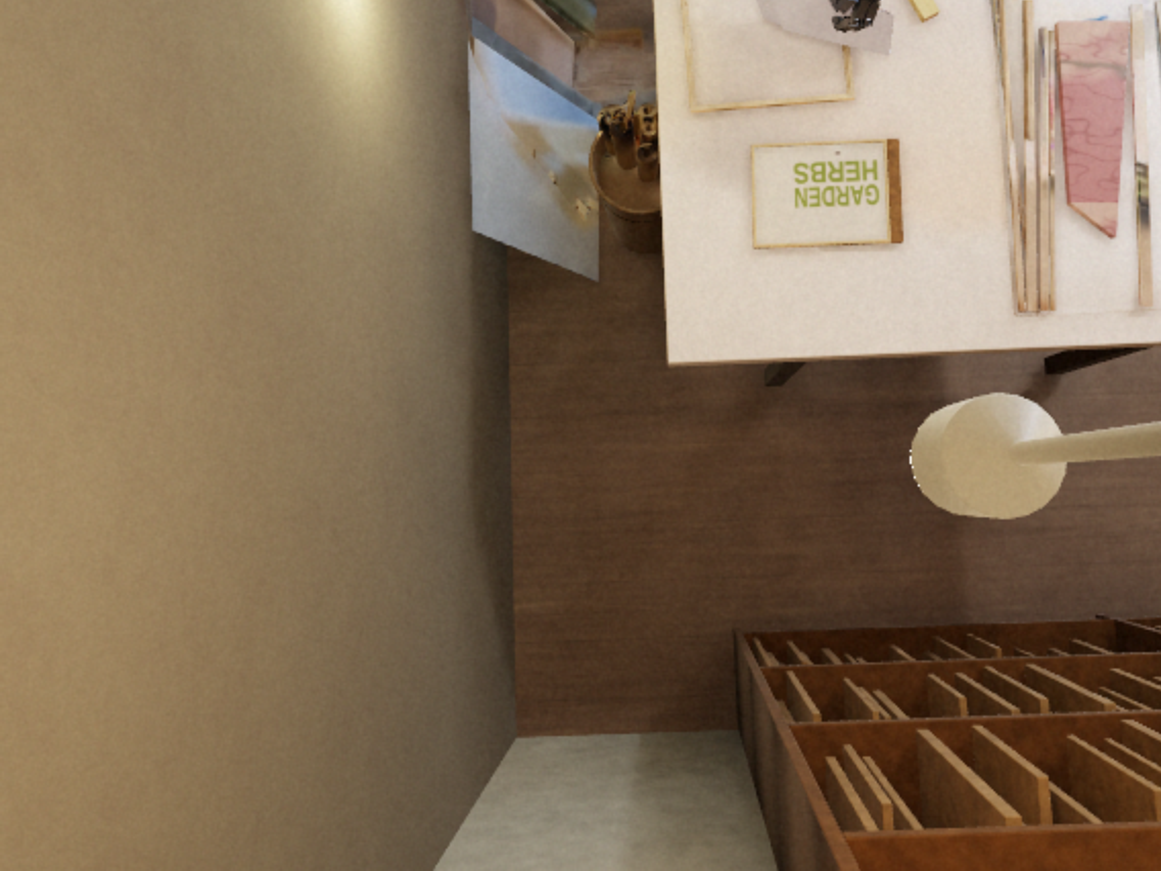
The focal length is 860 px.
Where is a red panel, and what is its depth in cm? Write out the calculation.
Pixel: (1084, 88)
Endpoints: (1092, 20), (1092, 224)
Apparent span = 224 - 20 = 204 px
Real span ~ 51.6 cm
Distance from the camera = focal length * real span / apparent span = 860 * 51.6 / 204 = 217.5 cm
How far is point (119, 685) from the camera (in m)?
0.848
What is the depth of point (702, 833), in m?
2.014
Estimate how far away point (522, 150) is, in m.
2.752
